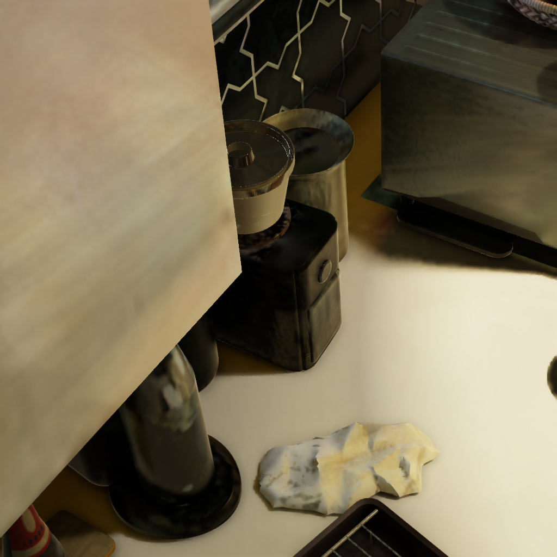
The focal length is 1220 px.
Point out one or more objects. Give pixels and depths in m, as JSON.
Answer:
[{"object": "wire rack", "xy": [344, 538], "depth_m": 1.280}, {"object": "crumpled tissue", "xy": [296, 476], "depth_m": 1.355}]

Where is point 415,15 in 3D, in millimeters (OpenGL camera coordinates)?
(174, 334, -1554)

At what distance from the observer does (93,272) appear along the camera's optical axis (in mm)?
812

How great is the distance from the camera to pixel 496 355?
4.860ft

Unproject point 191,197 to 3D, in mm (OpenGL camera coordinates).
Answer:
(-63, 58, -885)

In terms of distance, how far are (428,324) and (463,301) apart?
6.0cm

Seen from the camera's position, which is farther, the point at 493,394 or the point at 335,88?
the point at 335,88

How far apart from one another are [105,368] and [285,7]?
0.815 meters

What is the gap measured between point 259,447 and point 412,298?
297mm

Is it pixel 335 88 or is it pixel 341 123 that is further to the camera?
pixel 335 88

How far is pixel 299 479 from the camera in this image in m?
1.352

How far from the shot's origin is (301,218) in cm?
141.9

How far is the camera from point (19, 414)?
0.797m

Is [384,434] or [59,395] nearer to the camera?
[59,395]

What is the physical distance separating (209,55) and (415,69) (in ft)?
2.277

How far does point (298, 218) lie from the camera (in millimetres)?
1419

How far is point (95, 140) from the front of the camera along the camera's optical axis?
762mm

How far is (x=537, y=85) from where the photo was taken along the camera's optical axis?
143.2 cm
